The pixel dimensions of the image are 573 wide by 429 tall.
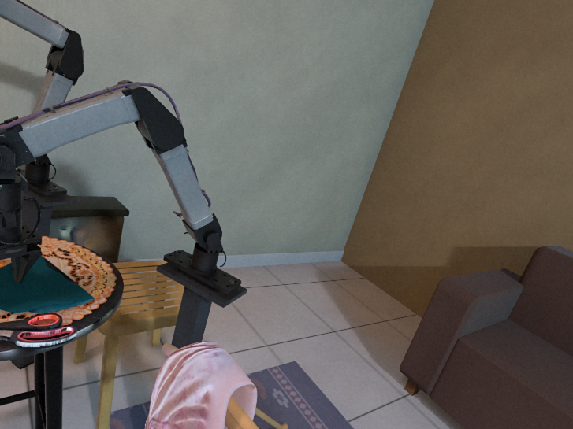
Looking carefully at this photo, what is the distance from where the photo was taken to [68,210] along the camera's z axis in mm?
1554

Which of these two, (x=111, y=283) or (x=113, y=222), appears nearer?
(x=111, y=283)

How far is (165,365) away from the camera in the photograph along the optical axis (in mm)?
630

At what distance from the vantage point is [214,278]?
2.901ft

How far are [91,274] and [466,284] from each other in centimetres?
151.7

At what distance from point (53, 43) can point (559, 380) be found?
2.145 metres

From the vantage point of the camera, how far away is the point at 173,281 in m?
1.351

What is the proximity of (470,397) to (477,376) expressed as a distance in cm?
10.0

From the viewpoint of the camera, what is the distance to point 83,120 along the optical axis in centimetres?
61.5

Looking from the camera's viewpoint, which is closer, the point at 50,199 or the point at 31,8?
the point at 31,8

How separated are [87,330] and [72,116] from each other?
38.6 cm

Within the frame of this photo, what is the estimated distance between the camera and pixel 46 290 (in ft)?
2.340

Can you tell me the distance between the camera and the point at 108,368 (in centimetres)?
111.0

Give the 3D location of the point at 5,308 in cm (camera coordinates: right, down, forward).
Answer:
(-49.5, 16.5, 64.9)

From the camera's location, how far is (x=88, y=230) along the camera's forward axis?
1647 mm

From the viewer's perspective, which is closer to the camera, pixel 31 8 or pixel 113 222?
pixel 31 8

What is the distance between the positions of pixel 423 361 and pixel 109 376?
4.317ft

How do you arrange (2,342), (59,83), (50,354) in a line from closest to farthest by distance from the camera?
(2,342) < (50,354) < (59,83)

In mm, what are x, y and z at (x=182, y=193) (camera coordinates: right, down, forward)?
(-218, -44, 772)

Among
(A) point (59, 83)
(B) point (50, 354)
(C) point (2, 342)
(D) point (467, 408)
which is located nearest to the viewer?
(C) point (2, 342)

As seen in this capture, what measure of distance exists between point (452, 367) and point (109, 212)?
1677 mm

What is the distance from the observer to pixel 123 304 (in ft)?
3.762

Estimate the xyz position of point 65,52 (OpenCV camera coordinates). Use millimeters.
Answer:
(-613, -451, 1029)
